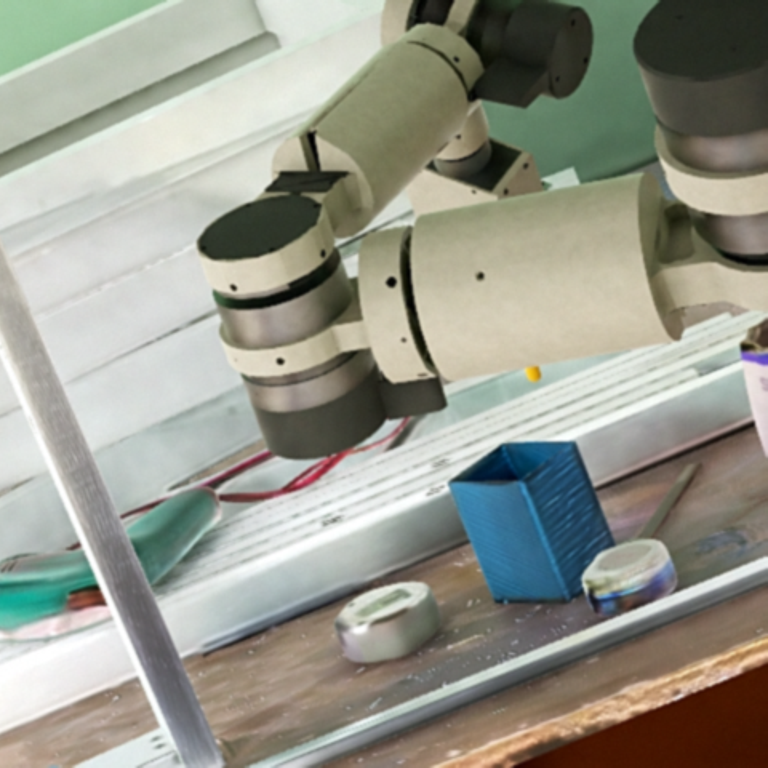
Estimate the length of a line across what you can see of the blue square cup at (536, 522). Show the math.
Actual span ≈ 9.0 cm
Endpoints: (473, 547), (598, 498)
Span in pixels = √((598 - 473)² + (547 - 498)²) = 134 px
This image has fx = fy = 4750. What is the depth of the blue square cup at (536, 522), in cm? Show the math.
Distance from the camera = focal length · actual span / span in pixels = 4750 · 9.0 / 134 = 319.0 cm
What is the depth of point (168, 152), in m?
3.477
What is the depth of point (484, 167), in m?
2.997
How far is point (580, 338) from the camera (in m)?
2.665
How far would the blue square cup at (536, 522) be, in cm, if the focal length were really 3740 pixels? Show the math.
Distance from the camera = focal length · actual span / span in pixels = 3740 · 9.0 / 134 = 251.2 cm
